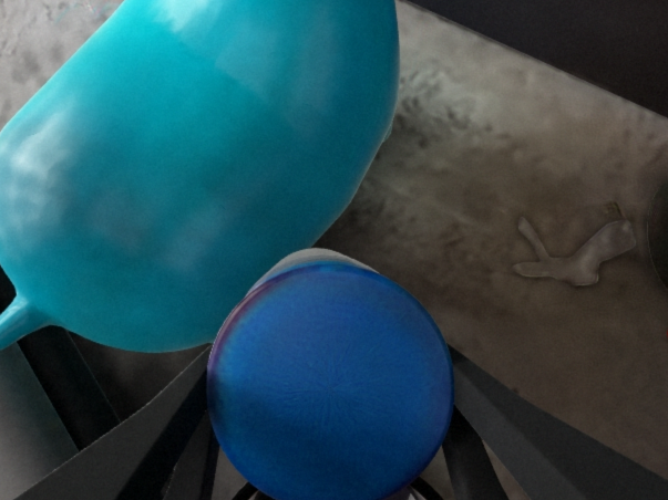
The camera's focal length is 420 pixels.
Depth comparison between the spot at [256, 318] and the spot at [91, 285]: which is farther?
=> The spot at [91, 285]
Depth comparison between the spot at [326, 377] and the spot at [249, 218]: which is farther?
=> The spot at [249, 218]
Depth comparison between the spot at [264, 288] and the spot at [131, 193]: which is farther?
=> The spot at [131, 193]
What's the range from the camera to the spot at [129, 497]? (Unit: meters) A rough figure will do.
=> Roughly 0.06 m
